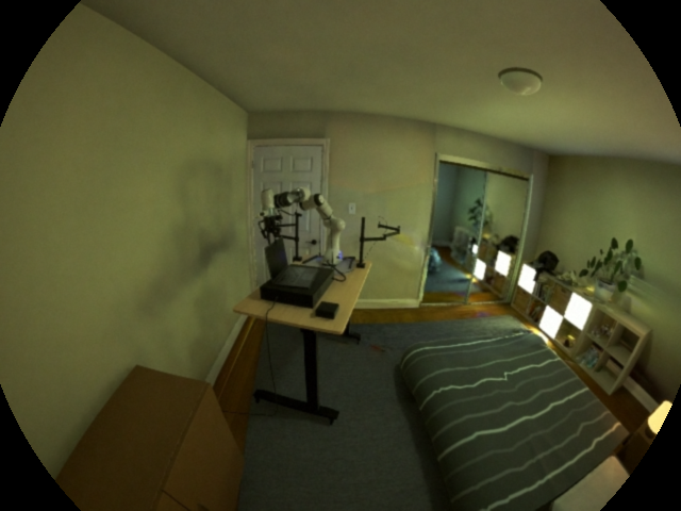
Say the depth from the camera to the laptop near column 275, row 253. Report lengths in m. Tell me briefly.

It's 1.59 metres away.

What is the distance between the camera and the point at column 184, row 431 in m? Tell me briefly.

0.63 metres, roughly.

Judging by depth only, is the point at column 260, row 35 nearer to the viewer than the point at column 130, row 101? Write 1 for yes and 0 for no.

0

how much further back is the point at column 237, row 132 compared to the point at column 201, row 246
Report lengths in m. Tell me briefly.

Around 0.52 metres, I think.

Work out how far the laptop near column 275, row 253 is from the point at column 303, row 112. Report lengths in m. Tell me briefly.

Looks like 1.86 metres.

